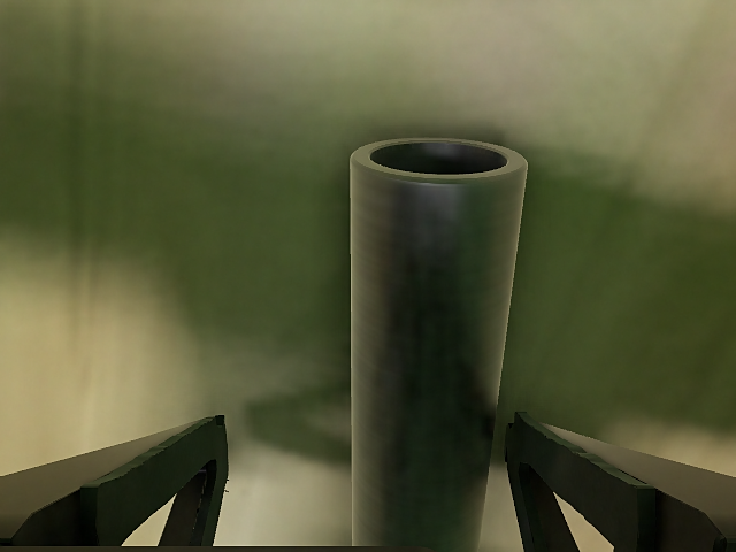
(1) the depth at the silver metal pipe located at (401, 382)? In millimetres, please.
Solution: Roughly 109 millimetres
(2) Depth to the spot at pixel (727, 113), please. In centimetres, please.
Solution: Roughly 11.7 centimetres
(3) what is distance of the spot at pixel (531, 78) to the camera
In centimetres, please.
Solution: Roughly 11.5 centimetres
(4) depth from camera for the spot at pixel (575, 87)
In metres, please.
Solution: Roughly 0.115 metres
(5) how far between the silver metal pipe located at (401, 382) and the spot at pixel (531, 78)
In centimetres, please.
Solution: Roughly 6.5 centimetres
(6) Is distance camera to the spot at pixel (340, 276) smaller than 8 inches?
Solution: Yes
